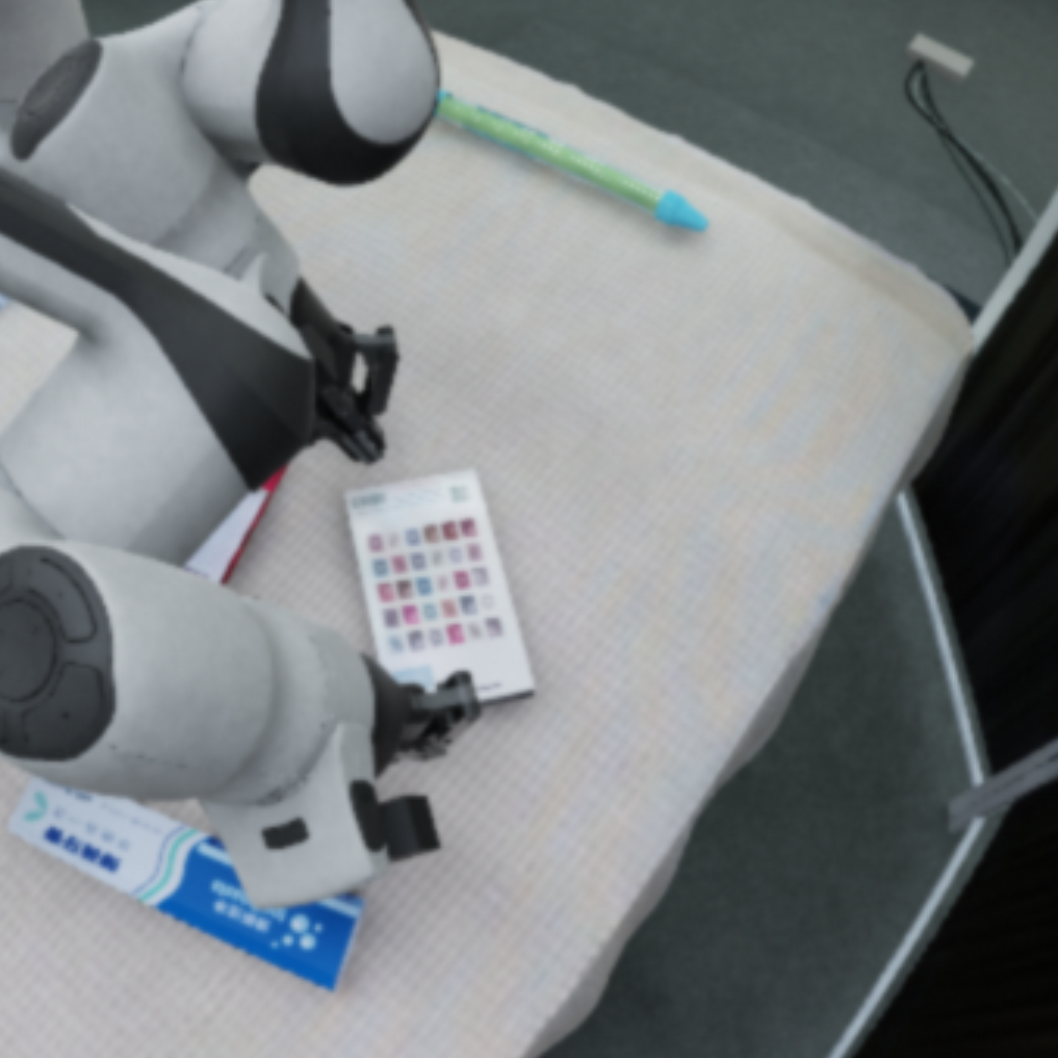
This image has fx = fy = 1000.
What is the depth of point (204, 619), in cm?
33.2
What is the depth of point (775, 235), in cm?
84.7
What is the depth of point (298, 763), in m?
0.393
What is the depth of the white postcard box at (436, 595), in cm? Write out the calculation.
Physical size ≈ 9.3 cm
Edge pixels: (368, 609), (505, 581)
Size in pixels = √((505 - 368)² + (609 - 581)²) = 140 px
Depth = focal length × physical size / size in pixels = 1000 × 9.3 / 140 = 66.4 cm
